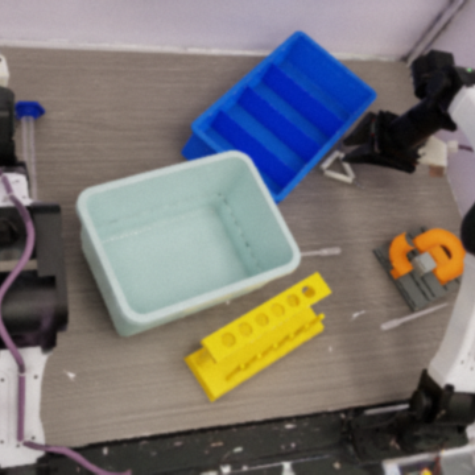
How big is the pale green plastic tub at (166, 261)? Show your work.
Actual span ≈ 29.2 cm
Edges: (91, 268), (274, 202)
Span in pixels = √((274 − 91)² + (268 − 202)²) = 195 px
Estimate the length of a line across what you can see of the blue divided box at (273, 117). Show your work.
Actual span ≈ 19.8 cm
Edges: (236, 83), (319, 160)
Span in pixels = √((319 − 236)² + (160 − 83)²) = 113 px
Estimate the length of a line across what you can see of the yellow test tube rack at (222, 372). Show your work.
Actual span ≈ 24.6 cm
Edges: (196, 377), (331, 291)
Span in pixels = √((331 − 196)² + (377 − 291)²) = 160 px
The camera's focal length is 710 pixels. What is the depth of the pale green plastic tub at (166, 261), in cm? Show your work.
Distance = focal length × actual span ÷ span in pixels = 710 × 29.2 ÷ 195 = 106.3 cm
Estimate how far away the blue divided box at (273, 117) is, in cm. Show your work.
Distance = focal length × actual span ÷ span in pixels = 710 × 19.8 ÷ 113 = 124.4 cm
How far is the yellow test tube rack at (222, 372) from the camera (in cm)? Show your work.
Distance = focal length × actual span ÷ span in pixels = 710 × 24.6 ÷ 160 = 109.2 cm
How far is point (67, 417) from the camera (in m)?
1.009
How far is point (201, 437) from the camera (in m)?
1.046
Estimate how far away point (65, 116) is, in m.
1.228
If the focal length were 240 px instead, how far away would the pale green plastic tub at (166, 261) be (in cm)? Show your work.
Distance = focal length × actual span ÷ span in pixels = 240 × 29.2 ÷ 195 = 35.9 cm
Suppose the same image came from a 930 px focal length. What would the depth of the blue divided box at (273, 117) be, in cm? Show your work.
Distance = focal length × actual span ÷ span in pixels = 930 × 19.8 ÷ 113 = 163.0 cm
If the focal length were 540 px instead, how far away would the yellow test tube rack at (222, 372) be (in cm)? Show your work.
Distance = focal length × actual span ÷ span in pixels = 540 × 24.6 ÷ 160 = 83.0 cm
